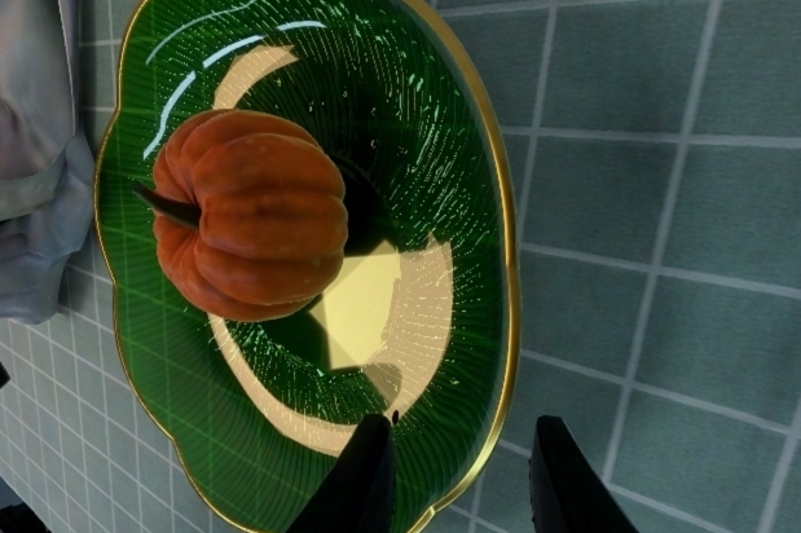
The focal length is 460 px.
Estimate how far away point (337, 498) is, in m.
0.08
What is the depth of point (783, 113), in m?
0.12
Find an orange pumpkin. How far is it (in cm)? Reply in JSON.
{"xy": [224, 220], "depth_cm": 15.5}
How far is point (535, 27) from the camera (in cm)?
15.2
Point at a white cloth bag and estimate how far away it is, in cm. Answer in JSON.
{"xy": [4, 87], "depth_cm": 29.0}
